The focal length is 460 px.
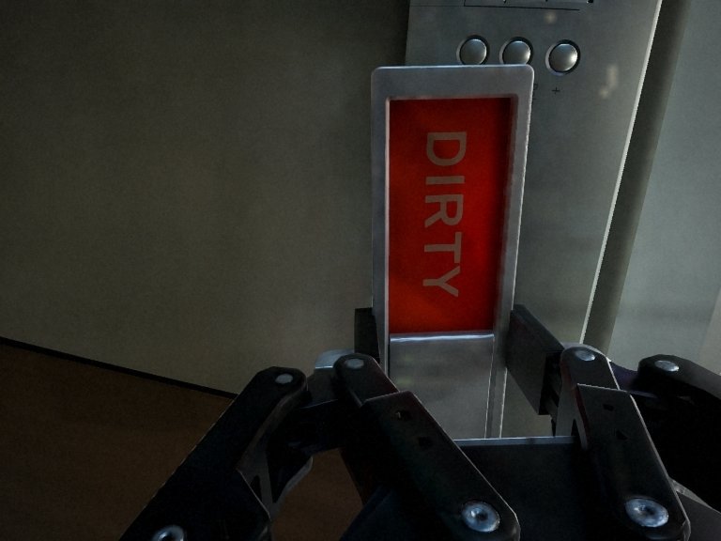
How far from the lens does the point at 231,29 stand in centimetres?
21.8

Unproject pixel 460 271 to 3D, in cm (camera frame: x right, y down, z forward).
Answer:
(3.4, 0.0, 16.0)

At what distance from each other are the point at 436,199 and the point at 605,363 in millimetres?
69

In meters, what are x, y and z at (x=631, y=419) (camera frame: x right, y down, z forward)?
(0.054, 0.030, 0.092)

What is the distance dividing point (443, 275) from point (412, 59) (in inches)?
3.64

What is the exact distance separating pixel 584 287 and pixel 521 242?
0.036 m

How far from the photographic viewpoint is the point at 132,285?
0.919 feet

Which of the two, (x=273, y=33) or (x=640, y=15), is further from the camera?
(x=273, y=33)

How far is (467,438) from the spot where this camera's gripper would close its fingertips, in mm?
44

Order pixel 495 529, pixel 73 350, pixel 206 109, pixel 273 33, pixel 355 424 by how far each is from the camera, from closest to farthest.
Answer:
pixel 495 529 → pixel 355 424 → pixel 273 33 → pixel 206 109 → pixel 73 350

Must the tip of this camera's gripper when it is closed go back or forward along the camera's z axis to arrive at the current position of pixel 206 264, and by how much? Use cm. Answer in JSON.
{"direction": "forward", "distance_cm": 8.9}

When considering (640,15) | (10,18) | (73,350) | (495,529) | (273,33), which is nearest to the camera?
(495,529)

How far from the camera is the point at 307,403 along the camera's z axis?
0.116m

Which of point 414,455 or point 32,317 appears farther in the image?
point 32,317

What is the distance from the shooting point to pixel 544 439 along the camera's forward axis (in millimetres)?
97

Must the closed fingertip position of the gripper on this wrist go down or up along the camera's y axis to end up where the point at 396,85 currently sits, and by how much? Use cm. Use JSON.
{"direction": "up", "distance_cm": 7.6}

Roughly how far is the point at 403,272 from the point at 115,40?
201 millimetres

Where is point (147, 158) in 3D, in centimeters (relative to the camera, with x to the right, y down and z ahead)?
(-11.6, -6.1, 25.2)

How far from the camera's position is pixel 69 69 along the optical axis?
251 millimetres

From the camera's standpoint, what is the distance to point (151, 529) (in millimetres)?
74

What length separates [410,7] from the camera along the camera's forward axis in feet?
0.602

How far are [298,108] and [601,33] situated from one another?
129mm

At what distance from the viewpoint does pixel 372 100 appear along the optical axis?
137mm

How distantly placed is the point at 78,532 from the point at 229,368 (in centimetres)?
24.5

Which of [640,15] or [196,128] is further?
[196,128]

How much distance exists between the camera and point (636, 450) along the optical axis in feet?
0.275

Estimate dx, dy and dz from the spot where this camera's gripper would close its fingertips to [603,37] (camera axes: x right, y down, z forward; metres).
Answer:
(0.064, -0.110, 0.003)
